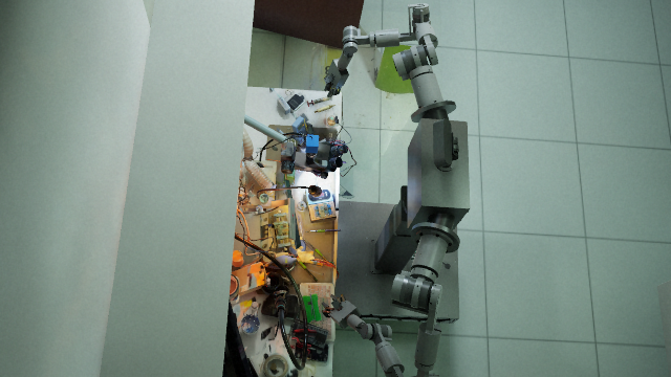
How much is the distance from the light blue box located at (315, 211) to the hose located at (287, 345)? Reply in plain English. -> Going straight from the light blue box located at (315, 211) to the hose located at (287, 345) covers 0.69 m.
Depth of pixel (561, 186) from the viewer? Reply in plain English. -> Along the camera's viewing axis, pixel (561, 186) is 4.18 m out.
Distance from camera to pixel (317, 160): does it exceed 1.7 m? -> yes
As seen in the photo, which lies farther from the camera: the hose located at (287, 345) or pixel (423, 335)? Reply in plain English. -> For the hose located at (287, 345) versus pixel (423, 335), the deeper object is the hose located at (287, 345).
